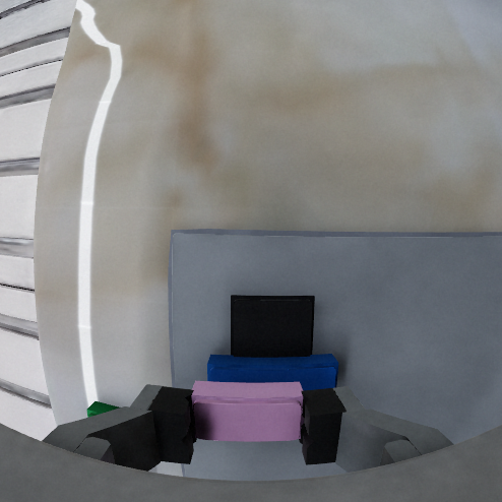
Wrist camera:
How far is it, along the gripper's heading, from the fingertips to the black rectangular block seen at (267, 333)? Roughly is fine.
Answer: Approx. 3 centimetres.
